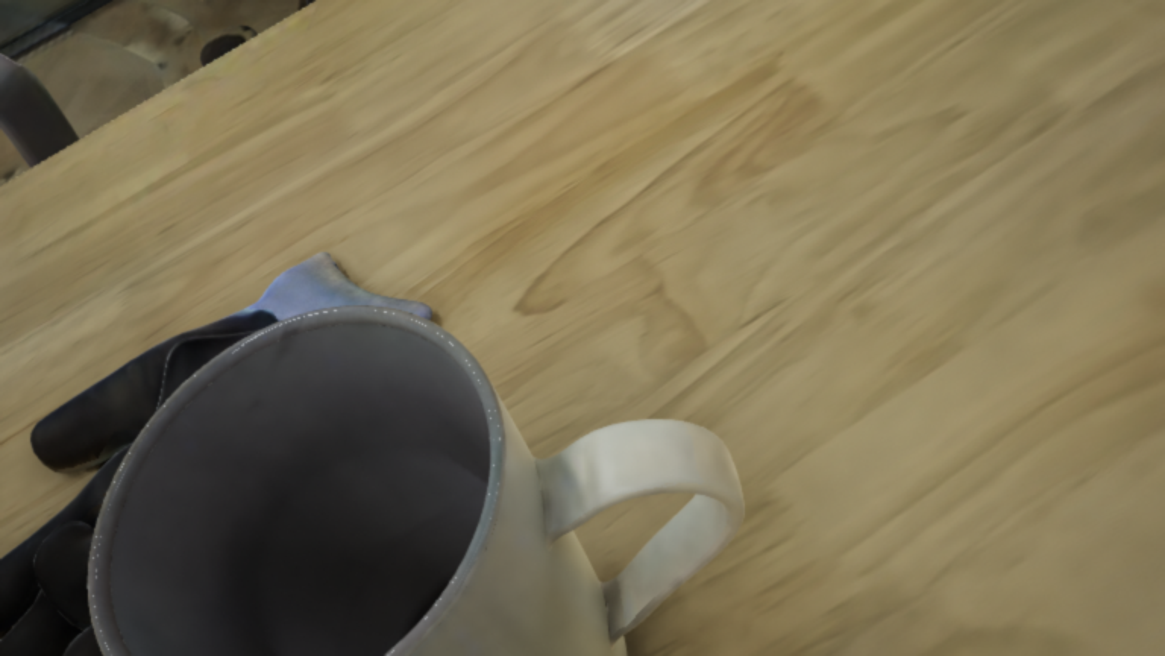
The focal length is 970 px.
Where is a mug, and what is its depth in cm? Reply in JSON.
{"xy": [389, 517], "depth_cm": 26.0}
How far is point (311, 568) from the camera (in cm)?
24.4
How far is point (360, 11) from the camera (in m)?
0.502
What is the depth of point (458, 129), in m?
0.425
